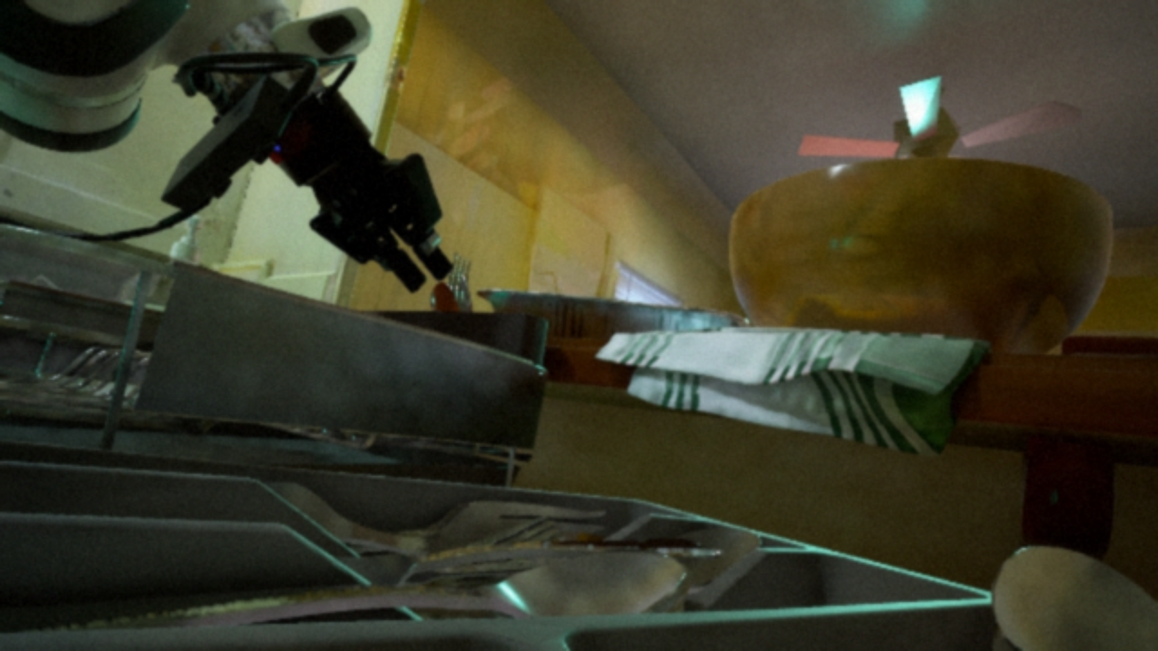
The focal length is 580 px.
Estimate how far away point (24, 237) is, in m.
0.218
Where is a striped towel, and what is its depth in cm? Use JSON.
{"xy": [880, 389], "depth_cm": 33.6}
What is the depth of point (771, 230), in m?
0.448
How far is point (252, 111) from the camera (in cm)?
34.2
